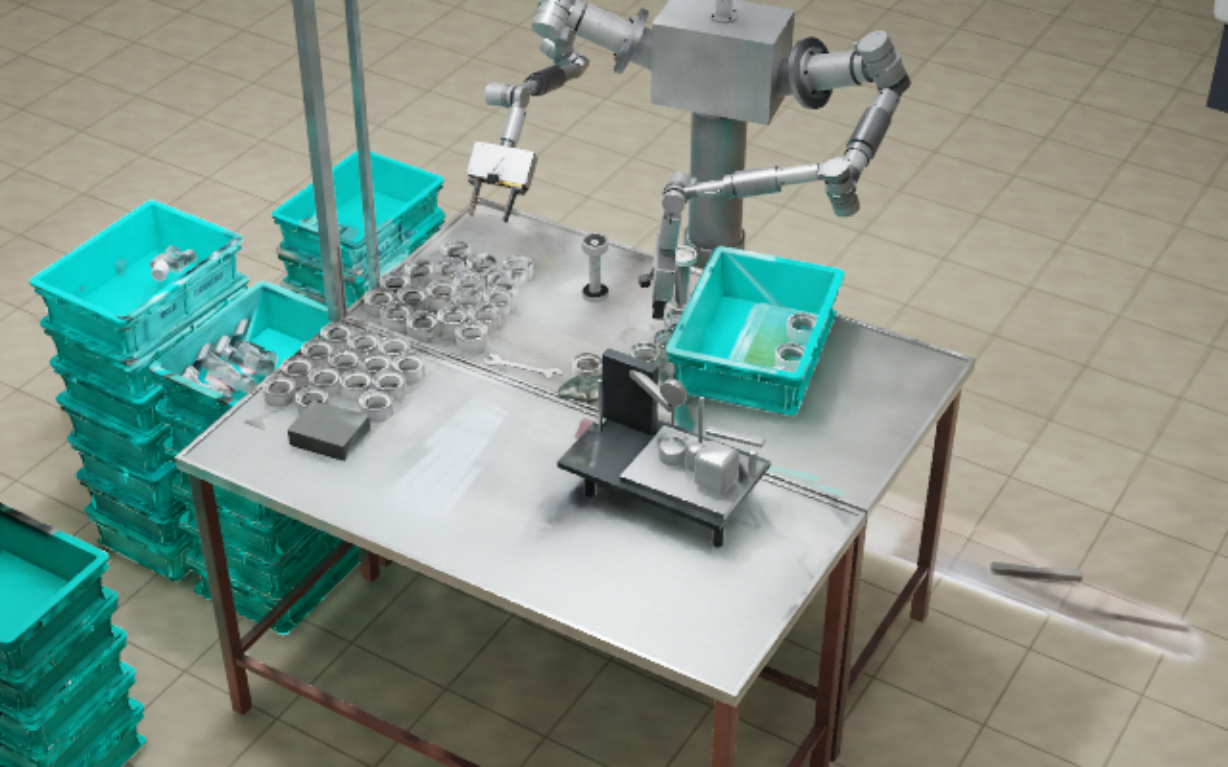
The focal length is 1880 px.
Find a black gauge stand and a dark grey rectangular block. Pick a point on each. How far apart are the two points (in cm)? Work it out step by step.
Black gauge stand: at (624, 463), depth ≈ 399.0 cm
Dark grey rectangular block: at (340, 428), depth ≈ 414.6 cm
Difference in the image plane ≈ 62.9 cm
Depth difference = 414.6 - 399.0 = 15.6 cm
Distance = √(difference in the image plane² + depth difference²) = √(62.9² + 15.6²) = 64.8 cm
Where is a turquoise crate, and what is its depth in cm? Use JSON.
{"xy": [741, 338], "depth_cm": 445.7}
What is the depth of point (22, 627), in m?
4.009
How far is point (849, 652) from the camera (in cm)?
430.4
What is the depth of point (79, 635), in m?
4.207
